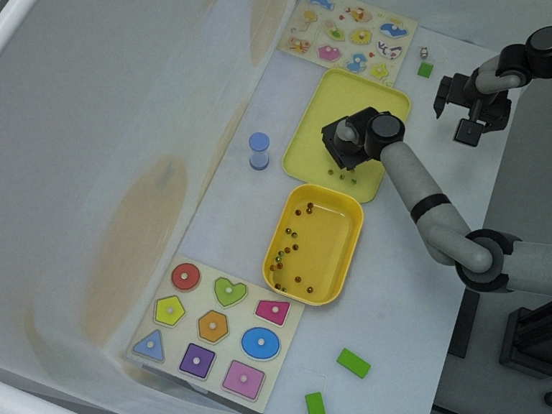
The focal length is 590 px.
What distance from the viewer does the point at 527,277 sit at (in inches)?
30.12

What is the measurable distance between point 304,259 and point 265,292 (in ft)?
0.341

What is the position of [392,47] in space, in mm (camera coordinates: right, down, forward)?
(274, -373, 1376)

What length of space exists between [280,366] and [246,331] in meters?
0.091

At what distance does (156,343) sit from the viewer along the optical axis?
110.2cm

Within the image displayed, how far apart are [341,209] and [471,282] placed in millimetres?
431

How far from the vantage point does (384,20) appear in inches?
55.46

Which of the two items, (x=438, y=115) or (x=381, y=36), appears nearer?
(x=438, y=115)

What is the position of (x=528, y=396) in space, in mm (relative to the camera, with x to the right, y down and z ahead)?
(695, 521, 1614)

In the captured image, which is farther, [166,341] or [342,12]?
[342,12]

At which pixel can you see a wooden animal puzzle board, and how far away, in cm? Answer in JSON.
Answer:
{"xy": [344, 19], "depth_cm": 140.7}

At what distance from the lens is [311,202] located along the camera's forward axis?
1225 mm

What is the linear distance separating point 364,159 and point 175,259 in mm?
421

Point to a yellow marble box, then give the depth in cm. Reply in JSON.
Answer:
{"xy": [333, 242], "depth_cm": 119.4}

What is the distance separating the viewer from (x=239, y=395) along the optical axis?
1.071 metres

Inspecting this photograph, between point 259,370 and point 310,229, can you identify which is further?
point 310,229

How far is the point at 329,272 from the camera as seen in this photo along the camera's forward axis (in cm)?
117.0

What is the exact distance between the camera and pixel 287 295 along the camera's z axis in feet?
3.651

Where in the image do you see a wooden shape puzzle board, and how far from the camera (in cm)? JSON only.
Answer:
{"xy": [192, 301], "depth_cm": 113.7}

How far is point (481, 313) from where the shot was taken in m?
1.699
